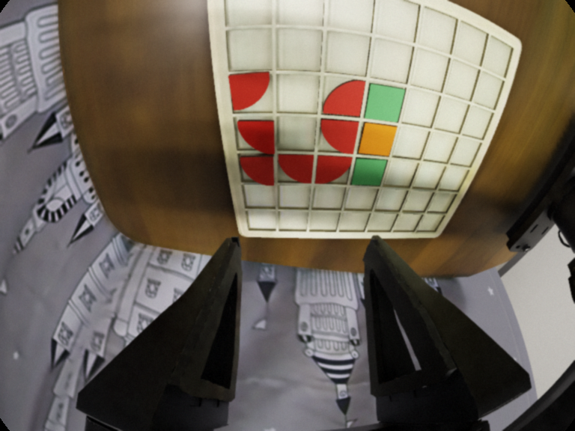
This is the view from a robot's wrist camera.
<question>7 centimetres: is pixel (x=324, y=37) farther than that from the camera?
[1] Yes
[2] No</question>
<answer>[1]</answer>
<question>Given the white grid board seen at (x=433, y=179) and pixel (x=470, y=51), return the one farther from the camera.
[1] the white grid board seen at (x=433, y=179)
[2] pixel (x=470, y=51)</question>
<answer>[1]</answer>
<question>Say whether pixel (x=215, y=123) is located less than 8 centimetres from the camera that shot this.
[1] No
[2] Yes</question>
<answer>[1]</answer>
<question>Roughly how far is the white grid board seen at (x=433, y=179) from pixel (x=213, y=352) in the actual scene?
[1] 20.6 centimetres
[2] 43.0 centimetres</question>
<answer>[1]</answer>
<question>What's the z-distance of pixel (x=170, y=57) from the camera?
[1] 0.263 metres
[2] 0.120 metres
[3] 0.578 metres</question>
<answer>[2]</answer>
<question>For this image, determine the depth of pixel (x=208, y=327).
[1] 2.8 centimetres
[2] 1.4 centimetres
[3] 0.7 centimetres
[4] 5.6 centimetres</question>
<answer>[4]</answer>
